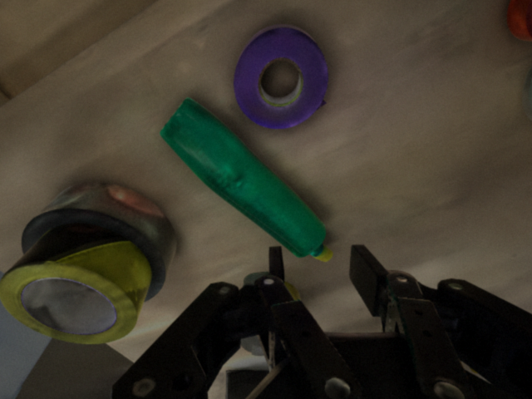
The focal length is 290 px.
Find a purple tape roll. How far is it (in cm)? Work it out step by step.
Position in the image: (253, 96)
Endpoints: (234, 76), (328, 76)
Apparent span = 328 - 234 = 94 px
Actual span ≈ 7.0 cm
Distance from the camera = focal length * actual span / apparent span = 290 * 7.0 / 94 = 21.6 cm
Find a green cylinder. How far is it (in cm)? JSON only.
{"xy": [252, 179], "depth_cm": 25.5}
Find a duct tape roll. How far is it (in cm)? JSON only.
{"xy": [159, 249], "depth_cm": 28.4}
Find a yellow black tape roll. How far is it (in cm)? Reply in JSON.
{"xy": [100, 263], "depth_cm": 23.7}
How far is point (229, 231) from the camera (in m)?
0.329
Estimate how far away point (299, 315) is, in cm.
9.1
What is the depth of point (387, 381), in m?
0.075
